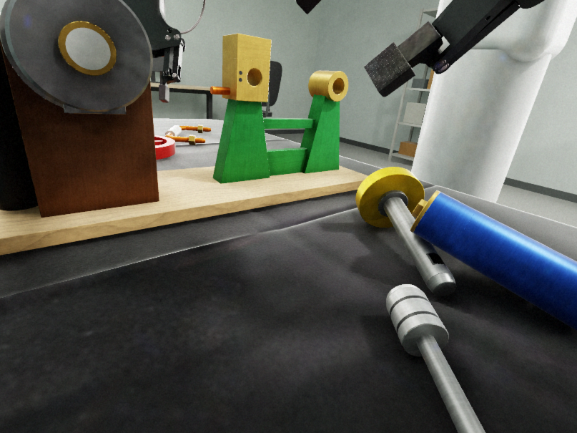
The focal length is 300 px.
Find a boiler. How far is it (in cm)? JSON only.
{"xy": [103, 36], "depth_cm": 13.5}
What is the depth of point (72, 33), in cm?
12.9
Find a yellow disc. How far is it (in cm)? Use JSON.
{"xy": [387, 200], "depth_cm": 21.2}
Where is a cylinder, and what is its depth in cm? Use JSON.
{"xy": [543, 275], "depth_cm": 13.6}
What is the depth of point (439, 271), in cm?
15.4
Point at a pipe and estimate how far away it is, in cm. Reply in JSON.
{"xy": [193, 139], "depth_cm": 44.6}
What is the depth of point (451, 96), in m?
0.517
